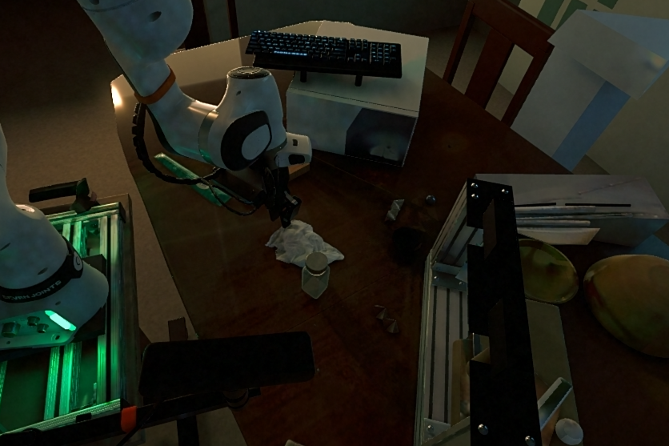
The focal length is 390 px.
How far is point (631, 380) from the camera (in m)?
0.737
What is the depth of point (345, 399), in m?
0.688
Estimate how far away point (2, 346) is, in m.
0.672
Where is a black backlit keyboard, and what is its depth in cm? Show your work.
Pixel: (318, 53)
Endpoints: (245, 53), (401, 66)
Span in the image = √((401 − 245)² + (66 − 53)²) = 157 px
Real span ≈ 39.0 cm
Depth = focal length × real span / span in the image = 390 × 39.0 / 157 = 96.9 cm
